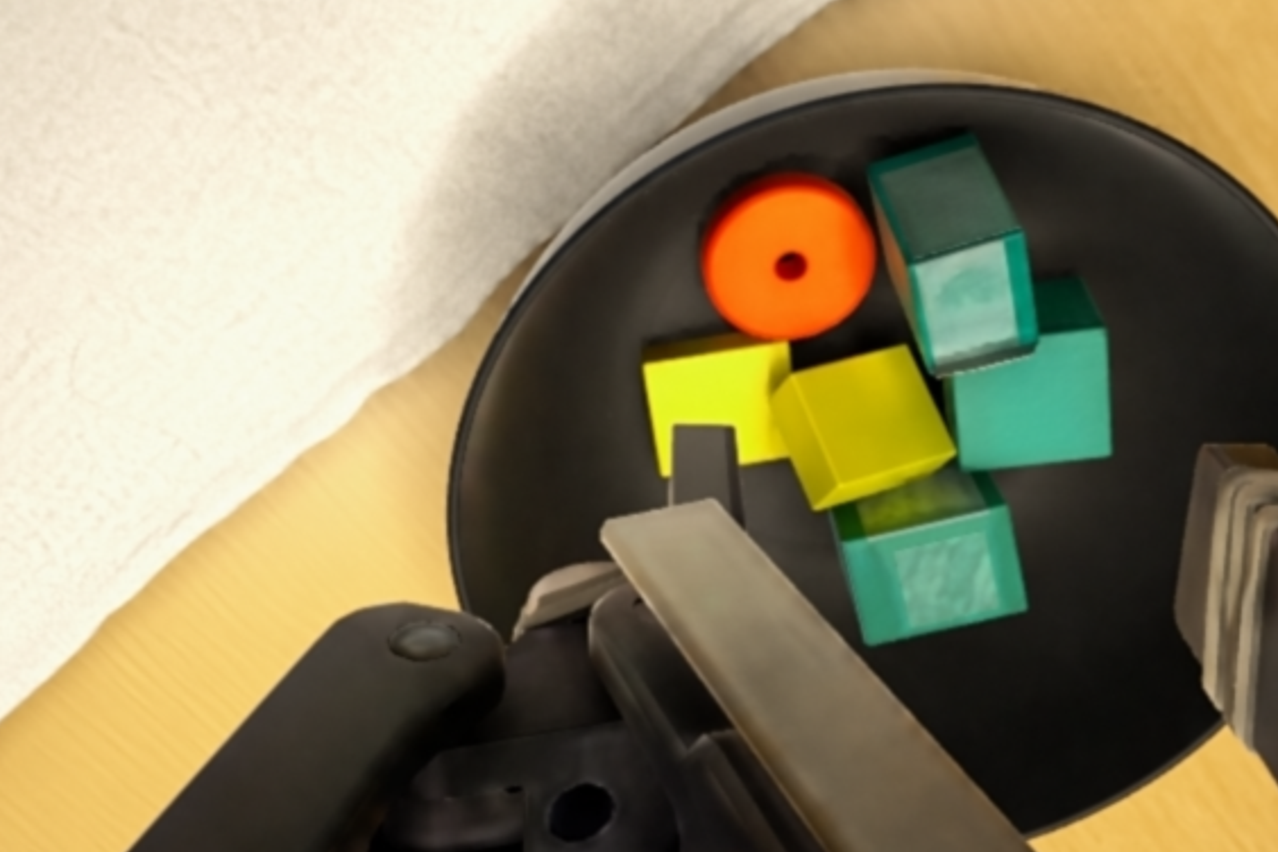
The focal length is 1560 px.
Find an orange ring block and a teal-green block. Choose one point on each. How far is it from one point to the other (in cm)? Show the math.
Orange ring block: at (744, 220), depth ≈ 32.1 cm
Teal-green block: at (936, 261), depth ≈ 29.4 cm
Gap across the image ≈ 3.5 cm
Depth gap = 32.1 - 29.4 = 2.7 cm
Straight-line distance = √(gap across the image² + depth gap²) = √(3.5² + 2.7²) = 4.4 cm
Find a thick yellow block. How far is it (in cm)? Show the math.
Location: (873, 404)
Edges: (788, 453), (931, 396)
Size in pixels = √((931 - 788)² + (453 - 396)²) = 154 px
Real size ≈ 3.3 cm
Distance = focal length · real size / size in pixels = 1560 · 3.3 / 154 = 33.4 cm
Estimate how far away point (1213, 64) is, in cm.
32.6
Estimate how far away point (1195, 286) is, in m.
0.320
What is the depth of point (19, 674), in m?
0.380
